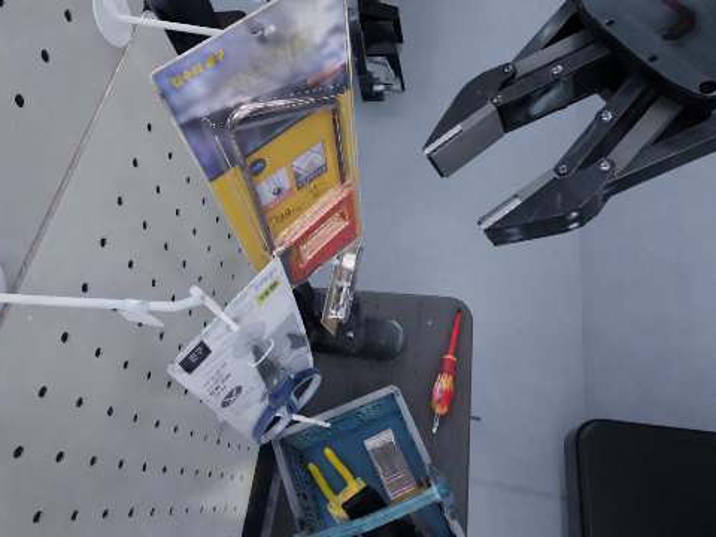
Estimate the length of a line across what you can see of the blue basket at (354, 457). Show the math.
True size ≈ 19.8 cm
Edge pixels: (289, 501), (430, 459)
Apparent size = √((430 − 289)² + (501 − 459)²) = 147 px
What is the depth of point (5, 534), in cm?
22.1
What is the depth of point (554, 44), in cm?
21.6
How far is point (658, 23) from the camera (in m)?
0.181
